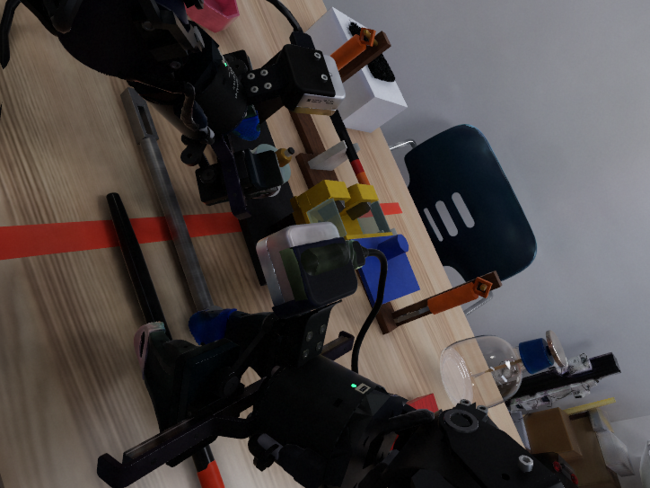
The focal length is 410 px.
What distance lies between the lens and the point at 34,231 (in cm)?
28.8

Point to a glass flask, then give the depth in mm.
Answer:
[491, 376], 500 mm

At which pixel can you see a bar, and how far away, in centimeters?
[139,113], 36.2 centimeters

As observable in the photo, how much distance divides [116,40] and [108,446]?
0.220 m

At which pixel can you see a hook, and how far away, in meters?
[447, 297], 0.430 meters

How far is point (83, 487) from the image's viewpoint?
25.3 centimetres

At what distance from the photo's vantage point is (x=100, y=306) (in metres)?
0.295

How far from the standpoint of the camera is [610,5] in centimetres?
87.9

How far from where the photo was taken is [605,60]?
96.0 centimetres

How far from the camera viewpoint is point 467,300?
41.9 centimetres

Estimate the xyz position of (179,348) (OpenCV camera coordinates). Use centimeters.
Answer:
(-7.0, 5.3, 23.3)

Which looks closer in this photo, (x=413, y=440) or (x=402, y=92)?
(x=413, y=440)

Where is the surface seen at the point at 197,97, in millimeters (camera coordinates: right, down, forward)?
(-74, -92, 272)

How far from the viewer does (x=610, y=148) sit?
1110mm

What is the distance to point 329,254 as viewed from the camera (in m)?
0.214

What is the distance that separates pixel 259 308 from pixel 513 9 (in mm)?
1018

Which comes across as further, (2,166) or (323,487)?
(2,166)

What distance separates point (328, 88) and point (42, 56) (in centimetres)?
20.7

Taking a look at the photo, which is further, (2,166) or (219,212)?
(219,212)

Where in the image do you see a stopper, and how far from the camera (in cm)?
(543, 351), 48.1 cm

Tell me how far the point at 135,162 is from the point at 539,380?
75.22 inches
